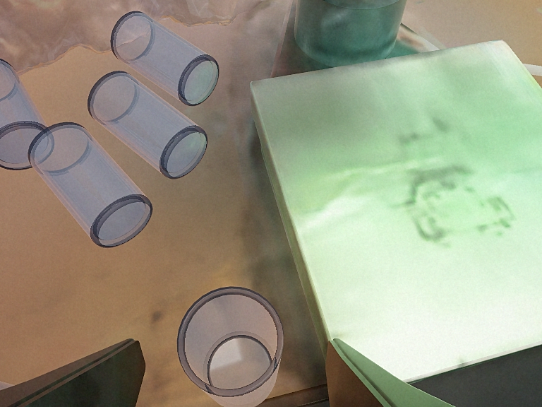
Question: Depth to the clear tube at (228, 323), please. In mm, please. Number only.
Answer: 152

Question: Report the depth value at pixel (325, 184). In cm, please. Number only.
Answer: 15.8

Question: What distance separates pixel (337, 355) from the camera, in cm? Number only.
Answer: 9.0

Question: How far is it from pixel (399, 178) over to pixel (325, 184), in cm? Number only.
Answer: 2.8

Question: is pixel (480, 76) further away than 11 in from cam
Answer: Nope.

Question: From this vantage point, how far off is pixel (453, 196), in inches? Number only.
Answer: 6.2

